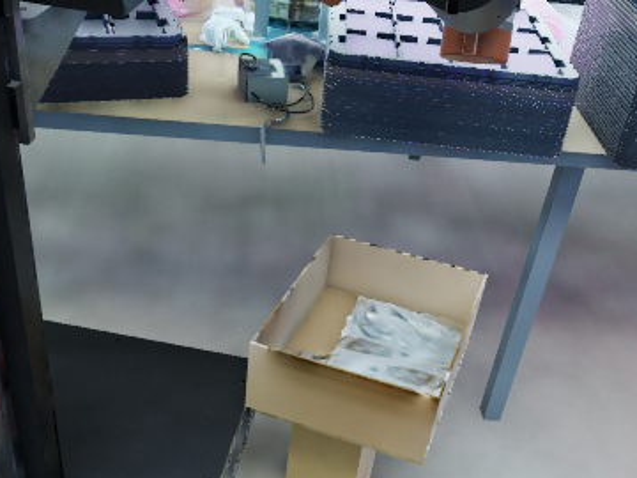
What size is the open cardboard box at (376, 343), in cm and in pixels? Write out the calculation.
Real span ≈ 31.0 cm
Opposite edges: (274, 311), (458, 369)
Span in the image = √((458 − 274)² + (369 − 311)²) = 193 px
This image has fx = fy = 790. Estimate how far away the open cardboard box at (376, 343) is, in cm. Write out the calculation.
Distance = focal length × real span / span in the image = 790 × 31.0 / 193 = 126.9 cm
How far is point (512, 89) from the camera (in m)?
1.181
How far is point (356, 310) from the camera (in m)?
1.453
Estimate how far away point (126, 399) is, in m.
1.285
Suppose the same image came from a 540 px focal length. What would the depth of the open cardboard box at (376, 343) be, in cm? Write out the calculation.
Distance = focal length × real span / span in the image = 540 × 31.0 / 193 = 86.7 cm
